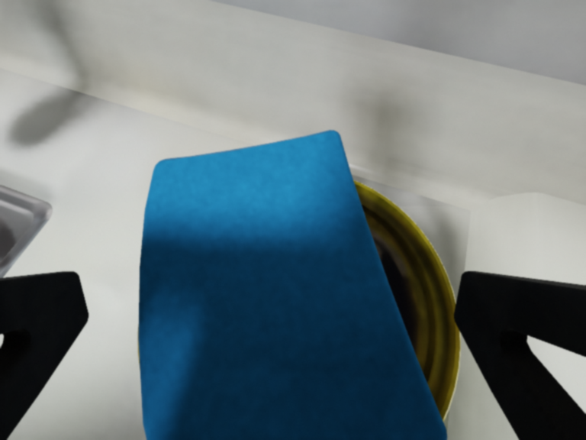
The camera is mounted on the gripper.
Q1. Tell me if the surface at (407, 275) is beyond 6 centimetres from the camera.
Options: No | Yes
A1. Yes

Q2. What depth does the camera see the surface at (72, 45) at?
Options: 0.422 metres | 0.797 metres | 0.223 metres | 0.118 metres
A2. 0.223 metres

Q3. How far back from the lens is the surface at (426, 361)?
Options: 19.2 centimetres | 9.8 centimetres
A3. 9.8 centimetres

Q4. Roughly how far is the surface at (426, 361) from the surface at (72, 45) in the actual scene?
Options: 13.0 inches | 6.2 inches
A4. 13.0 inches

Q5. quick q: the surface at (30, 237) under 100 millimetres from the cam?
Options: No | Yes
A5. No

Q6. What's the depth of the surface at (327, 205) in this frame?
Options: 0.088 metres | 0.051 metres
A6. 0.088 metres

